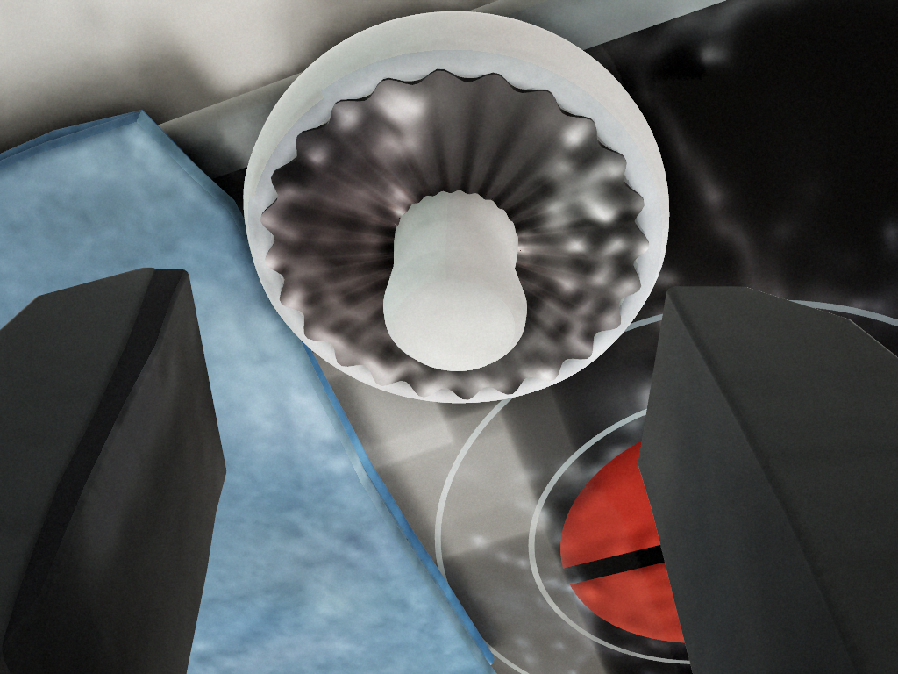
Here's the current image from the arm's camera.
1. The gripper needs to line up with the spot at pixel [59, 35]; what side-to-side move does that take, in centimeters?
left: 4.5 cm
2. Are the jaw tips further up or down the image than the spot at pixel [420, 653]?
up
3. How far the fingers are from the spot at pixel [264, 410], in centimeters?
about 5.5 cm
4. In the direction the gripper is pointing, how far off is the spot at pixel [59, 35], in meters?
about 0.051 m
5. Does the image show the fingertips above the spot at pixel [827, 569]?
yes
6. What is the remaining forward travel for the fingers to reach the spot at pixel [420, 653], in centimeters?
about 3.7 cm
